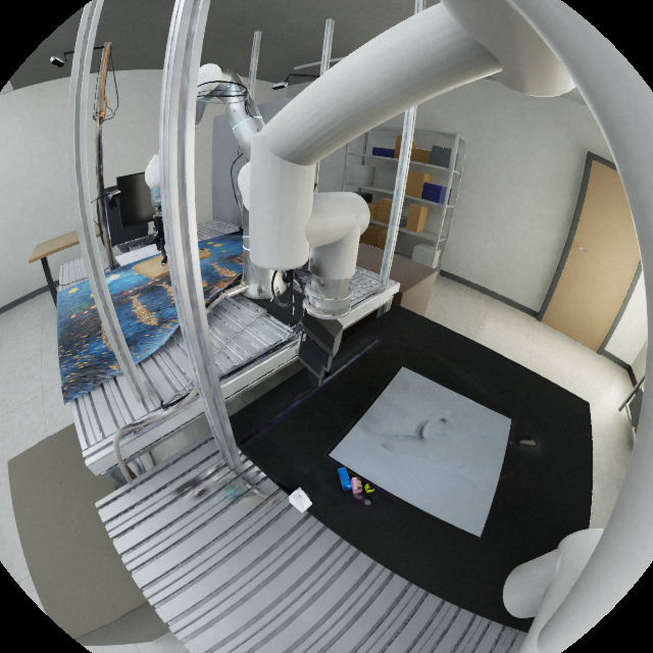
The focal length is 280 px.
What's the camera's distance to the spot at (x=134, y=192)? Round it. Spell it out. One hundred twenty-six centimetres.
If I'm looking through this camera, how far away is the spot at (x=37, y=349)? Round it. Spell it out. One hundred forty-six centimetres.
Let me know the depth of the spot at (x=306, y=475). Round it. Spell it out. Fifty-two centimetres.
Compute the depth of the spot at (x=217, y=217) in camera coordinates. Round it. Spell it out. One hundred ninety-two centimetres.
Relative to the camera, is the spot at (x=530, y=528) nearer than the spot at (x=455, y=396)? Yes.
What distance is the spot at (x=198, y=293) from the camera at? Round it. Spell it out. Thirty centimetres.
